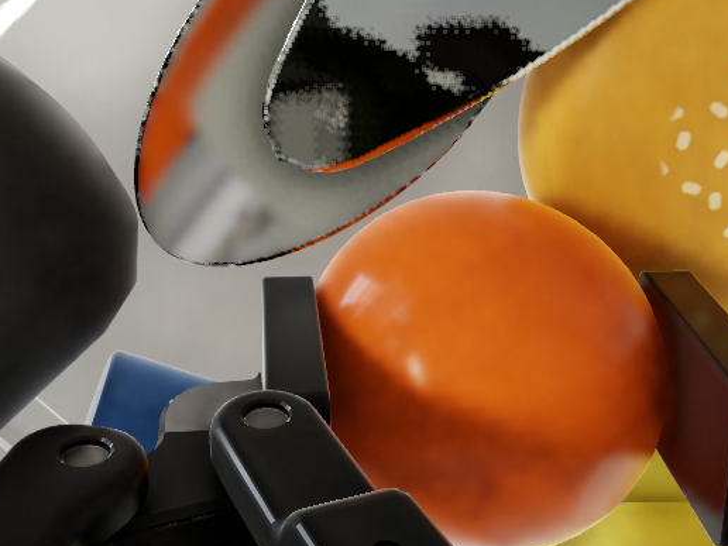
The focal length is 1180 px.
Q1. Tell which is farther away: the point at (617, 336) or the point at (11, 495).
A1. The point at (617, 336)

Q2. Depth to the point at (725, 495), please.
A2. About 14.1 centimetres

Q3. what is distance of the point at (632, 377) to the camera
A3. About 14.9 centimetres

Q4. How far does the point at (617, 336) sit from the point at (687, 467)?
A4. About 2.0 centimetres

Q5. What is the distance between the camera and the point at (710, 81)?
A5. About 16.2 centimetres

